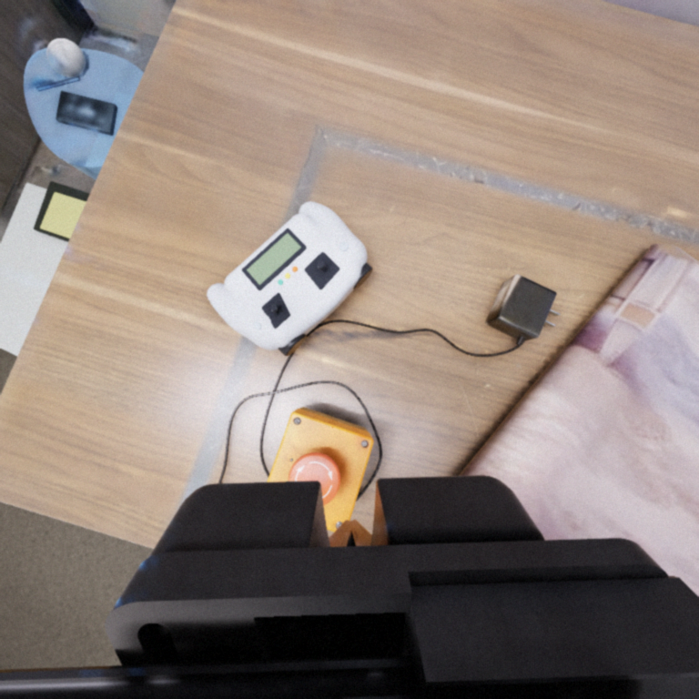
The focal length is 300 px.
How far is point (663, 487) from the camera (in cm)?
27.4
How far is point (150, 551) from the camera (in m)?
1.082
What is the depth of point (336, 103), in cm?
34.4
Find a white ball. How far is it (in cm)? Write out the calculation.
Pixel: (65, 58)
Edge pixels: (58, 73), (73, 42)
Span in the image = √((73 - 58)² + (73 - 42)²) = 34 px
Physical span ≈ 9.6 cm
Depth = focal length · physical span / span in the image = 300 · 9.6 / 34 = 84.7 cm
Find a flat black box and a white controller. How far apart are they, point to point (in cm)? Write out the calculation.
Flat black box: at (85, 113), depth ≈ 86.5 cm
White controller: at (286, 303), depth ≈ 27.3 cm
Difference across the image ≈ 95.3 cm
Depth difference = 86.5 - 27.3 = 59.2 cm
Straight-line distance = √(difference across the image² + depth difference²) = √(95.3² + 59.2²) = 112.2 cm
